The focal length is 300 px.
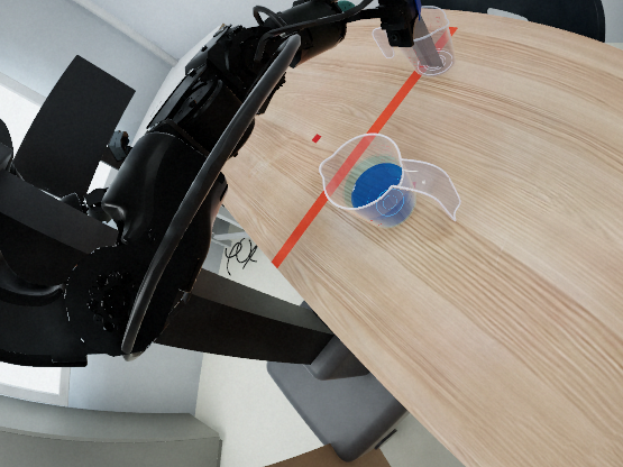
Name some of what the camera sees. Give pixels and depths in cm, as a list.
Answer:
- clear measuring cup [347,175]: 35.9 cm
- orange tape [287,243]: 45.5 cm

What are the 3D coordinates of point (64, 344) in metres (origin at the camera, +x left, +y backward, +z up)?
(0.125, -0.109, -0.056)

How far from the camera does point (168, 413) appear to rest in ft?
4.355

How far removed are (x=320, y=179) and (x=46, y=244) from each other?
0.379 metres

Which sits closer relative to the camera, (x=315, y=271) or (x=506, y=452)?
(x=506, y=452)

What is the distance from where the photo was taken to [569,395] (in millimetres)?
176

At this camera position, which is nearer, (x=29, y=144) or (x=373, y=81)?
(x=373, y=81)

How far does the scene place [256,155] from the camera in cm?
59.5

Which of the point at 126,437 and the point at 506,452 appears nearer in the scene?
the point at 506,452

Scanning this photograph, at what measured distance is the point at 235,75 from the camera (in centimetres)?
20.8

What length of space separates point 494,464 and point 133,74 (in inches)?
76.77

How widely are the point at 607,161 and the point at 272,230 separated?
0.488 m

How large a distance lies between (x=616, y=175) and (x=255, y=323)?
0.520 metres

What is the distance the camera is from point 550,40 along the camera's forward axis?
0.283 m

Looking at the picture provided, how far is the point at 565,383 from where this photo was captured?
0.604ft

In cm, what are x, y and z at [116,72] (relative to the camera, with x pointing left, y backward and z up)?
(104.9, -121.2, 86.9)

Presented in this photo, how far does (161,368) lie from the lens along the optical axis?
1356 millimetres

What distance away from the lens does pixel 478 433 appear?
0.216 meters
